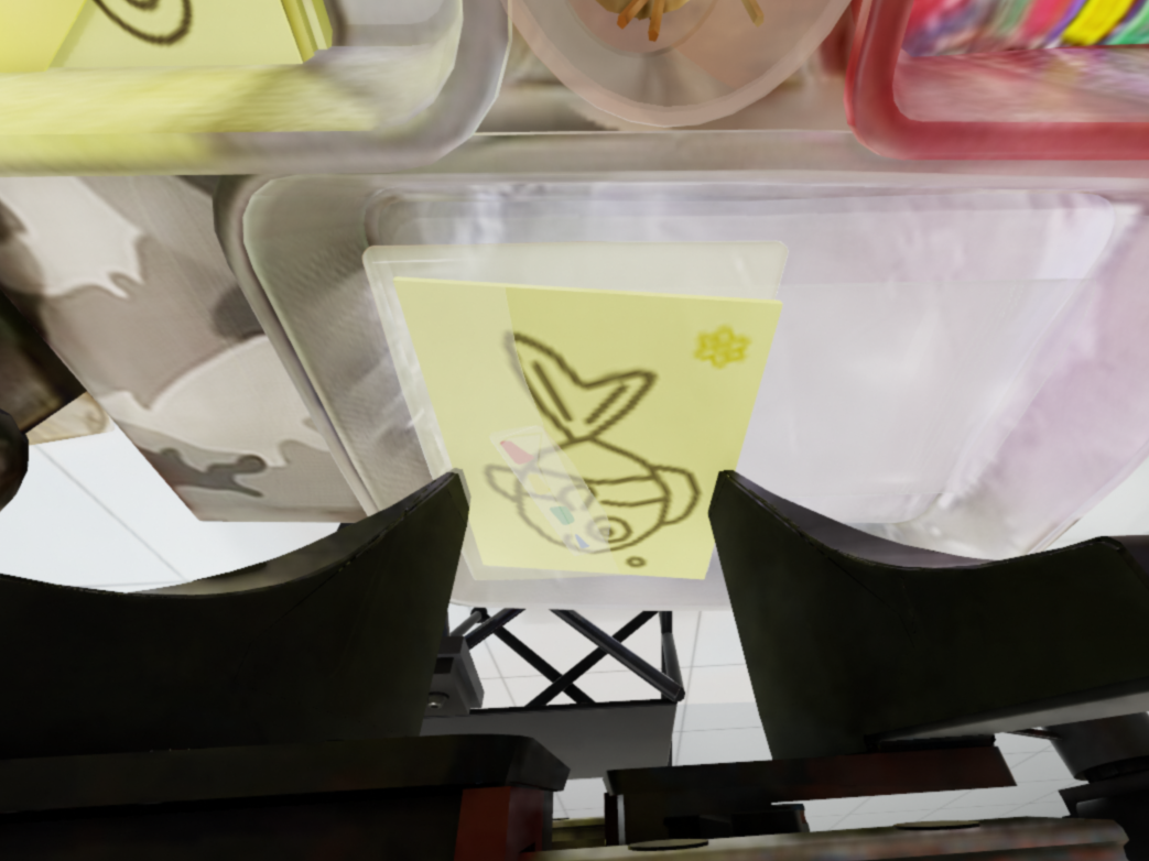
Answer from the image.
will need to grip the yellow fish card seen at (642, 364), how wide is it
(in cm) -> about 9.0 centimetres
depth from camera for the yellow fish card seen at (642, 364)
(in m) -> about 0.112 metres
